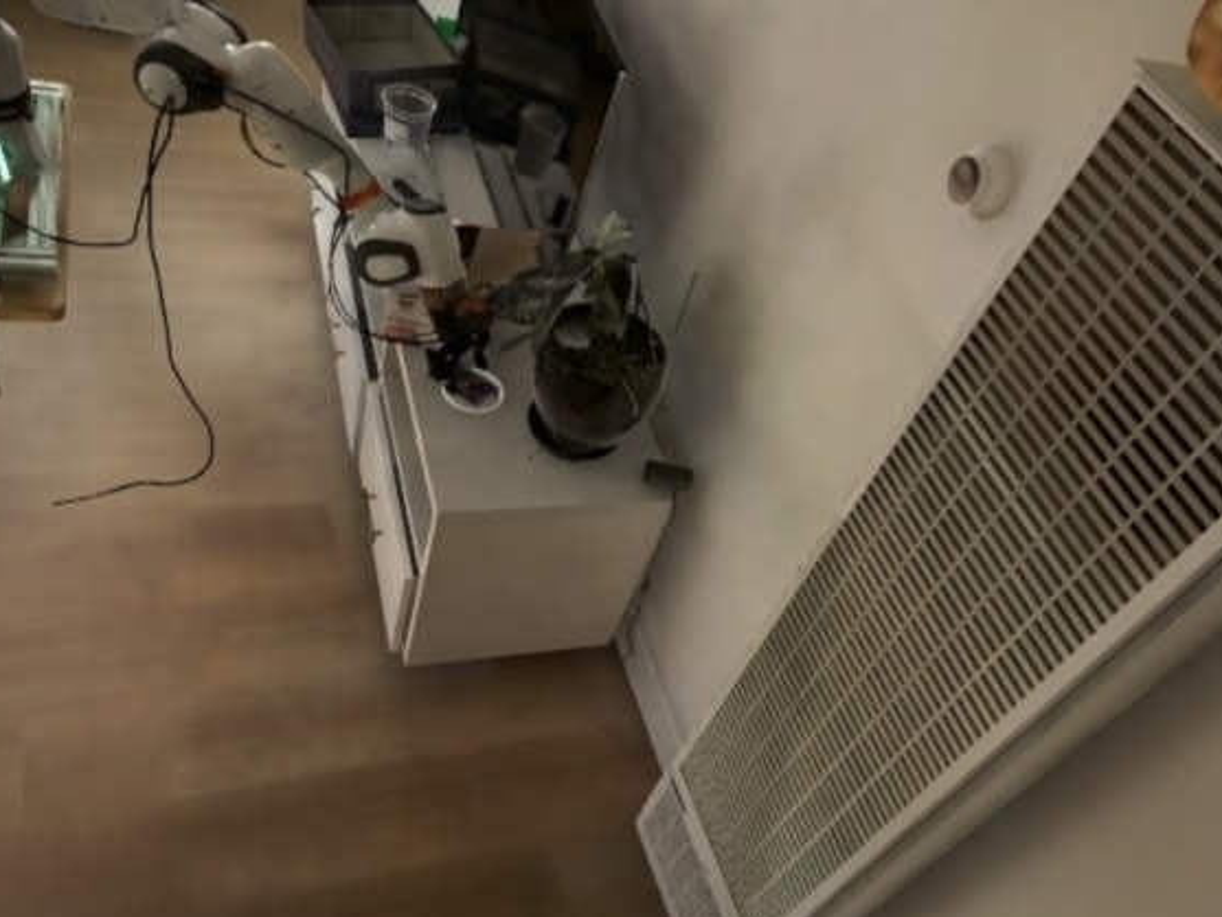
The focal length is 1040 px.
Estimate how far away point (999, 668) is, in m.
1.143
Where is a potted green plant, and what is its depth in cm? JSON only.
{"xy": [595, 358], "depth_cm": 183.6}
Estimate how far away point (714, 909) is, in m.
1.826
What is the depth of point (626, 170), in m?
2.203
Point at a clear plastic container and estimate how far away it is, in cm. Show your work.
Pixel: (398, 130)
Endpoints: (409, 86), (409, 164)
Span in the image = 164 - 86 = 78 px
Physical span ≈ 16.8 cm
Distance from the camera = focal length · physical span / span in the image = 1040 · 16.8 / 78 = 224.0 cm
